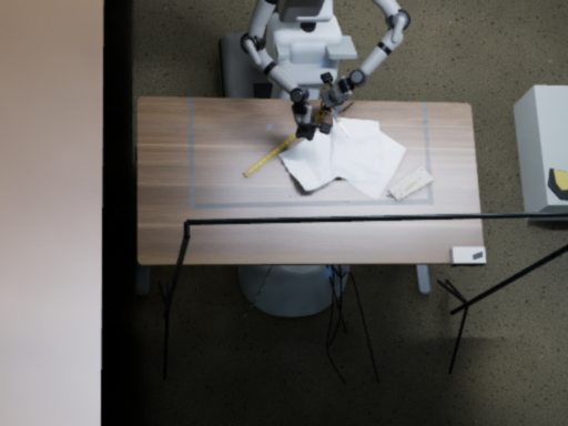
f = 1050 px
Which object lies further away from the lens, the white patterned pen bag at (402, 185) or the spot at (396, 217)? the white patterned pen bag at (402, 185)
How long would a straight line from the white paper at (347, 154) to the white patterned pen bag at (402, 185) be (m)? 0.3 m
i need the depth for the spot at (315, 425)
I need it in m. 5.0 m
